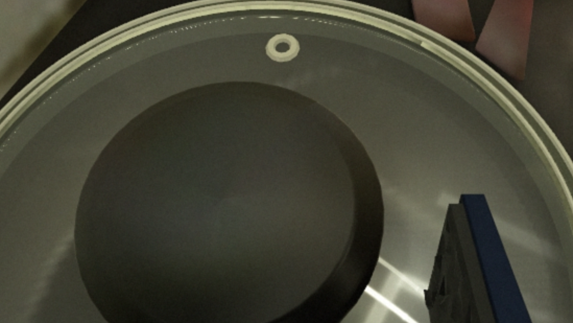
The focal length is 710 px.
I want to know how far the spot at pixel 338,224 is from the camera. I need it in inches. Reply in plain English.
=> About 4.9 inches.
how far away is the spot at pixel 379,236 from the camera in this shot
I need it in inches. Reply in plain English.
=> I'd say 5.0 inches.
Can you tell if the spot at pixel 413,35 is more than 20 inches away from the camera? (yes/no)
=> no
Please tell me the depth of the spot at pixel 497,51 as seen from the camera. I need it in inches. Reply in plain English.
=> Estimated at 7.3 inches.
